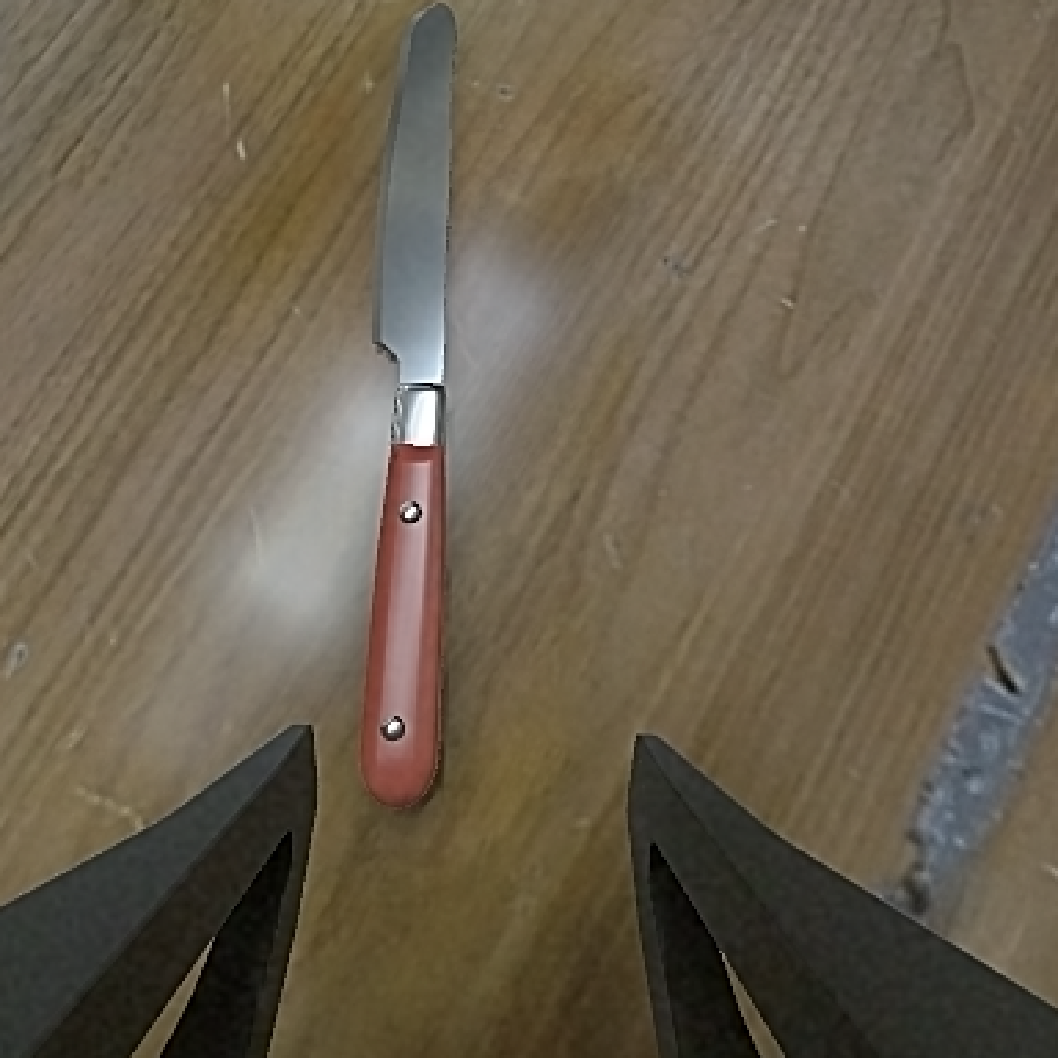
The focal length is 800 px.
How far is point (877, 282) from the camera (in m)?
0.219
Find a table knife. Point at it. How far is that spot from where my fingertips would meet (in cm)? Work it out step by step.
Where the fingertips would meet: pixel (473, 767), depth: about 11.5 cm
Table knife: pixel (389, 690), depth: about 18.4 cm
Ahead = object depth - fingertip depth = 18.4 - 11.5 = 6.9 cm
Right of the fingertips: about -2.1 cm
Down from the fingertips: about 0.3 cm
Distance = sqrt(ahead^2 + right^2 + down^2) = sqrt(6.9^2 + (-2.1)^2 + 0.3^2) = 7.2 cm
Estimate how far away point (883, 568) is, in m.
0.206
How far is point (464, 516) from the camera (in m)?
0.203
